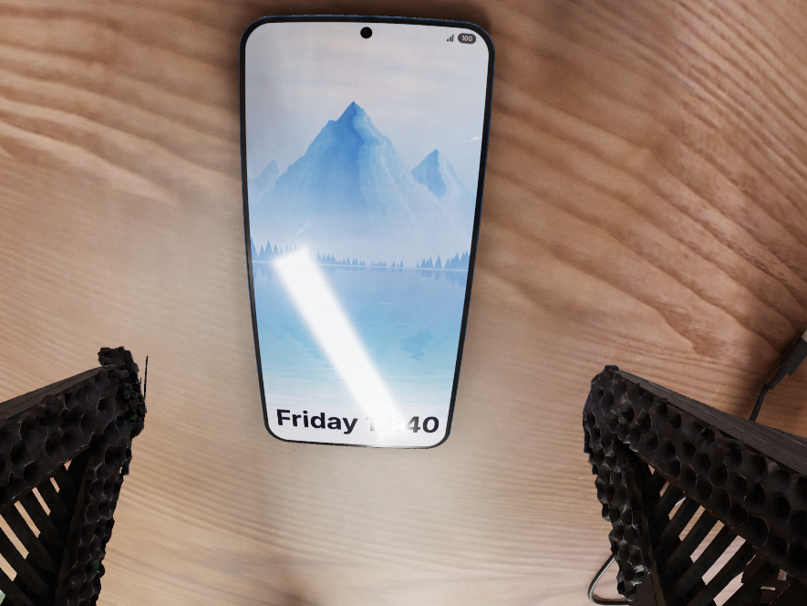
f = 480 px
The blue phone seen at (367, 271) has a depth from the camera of 15.5 cm.
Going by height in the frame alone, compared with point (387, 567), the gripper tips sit higher.
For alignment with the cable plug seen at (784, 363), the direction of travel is right.
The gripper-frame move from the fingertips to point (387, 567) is 0.6 cm right, 19.7 cm down and 7.4 cm forward.
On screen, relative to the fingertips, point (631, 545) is lower.
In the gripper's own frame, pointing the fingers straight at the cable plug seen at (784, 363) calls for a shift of 21.3 cm right and 6.3 cm down.
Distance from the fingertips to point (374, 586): 23.4 cm.
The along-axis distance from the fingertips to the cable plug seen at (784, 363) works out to 7.1 cm.
